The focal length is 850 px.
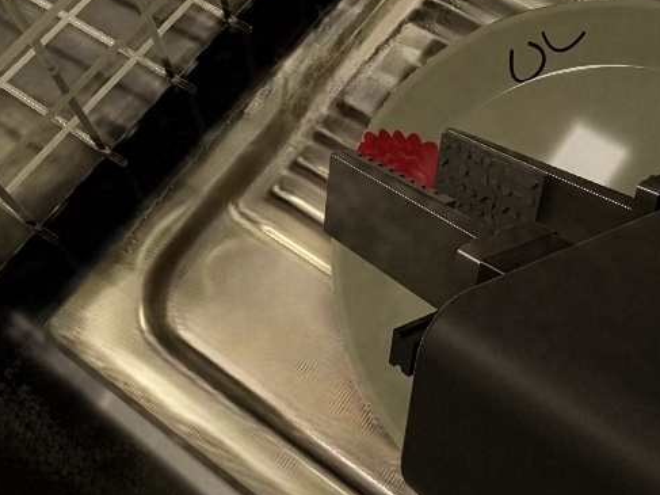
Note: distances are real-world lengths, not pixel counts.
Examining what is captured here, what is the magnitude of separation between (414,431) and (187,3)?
343 millimetres

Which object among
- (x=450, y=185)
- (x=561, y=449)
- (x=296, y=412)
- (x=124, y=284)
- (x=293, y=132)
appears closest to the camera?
(x=561, y=449)

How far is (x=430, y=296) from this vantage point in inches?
7.99

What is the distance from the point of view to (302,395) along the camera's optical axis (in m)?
0.420

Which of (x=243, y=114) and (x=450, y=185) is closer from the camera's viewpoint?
(x=450, y=185)

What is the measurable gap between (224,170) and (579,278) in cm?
33.3

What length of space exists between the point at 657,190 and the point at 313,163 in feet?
0.928

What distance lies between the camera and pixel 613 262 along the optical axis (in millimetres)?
158

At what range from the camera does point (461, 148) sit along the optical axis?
0.805ft

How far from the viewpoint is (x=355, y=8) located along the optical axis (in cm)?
49.9

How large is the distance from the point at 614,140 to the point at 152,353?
10.42 inches

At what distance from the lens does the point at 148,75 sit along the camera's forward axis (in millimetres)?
489

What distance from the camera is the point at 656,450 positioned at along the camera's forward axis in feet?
0.374

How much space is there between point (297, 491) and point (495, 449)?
27.6cm

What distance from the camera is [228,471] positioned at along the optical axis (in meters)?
0.401

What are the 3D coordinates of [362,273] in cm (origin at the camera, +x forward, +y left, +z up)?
(42.1, -1.6, -1.3)

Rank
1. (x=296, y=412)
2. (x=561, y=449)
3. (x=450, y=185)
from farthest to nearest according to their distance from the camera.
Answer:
(x=296, y=412), (x=450, y=185), (x=561, y=449)

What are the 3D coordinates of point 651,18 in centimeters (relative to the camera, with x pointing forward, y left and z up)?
(46.0, -18.1, 12.9)

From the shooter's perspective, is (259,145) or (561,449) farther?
(259,145)

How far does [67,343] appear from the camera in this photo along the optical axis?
0.434 metres

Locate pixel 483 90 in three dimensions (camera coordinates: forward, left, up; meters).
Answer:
(0.464, -0.085, 0.088)

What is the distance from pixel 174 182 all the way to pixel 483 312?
0.347 metres

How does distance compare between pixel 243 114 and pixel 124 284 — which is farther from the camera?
pixel 243 114
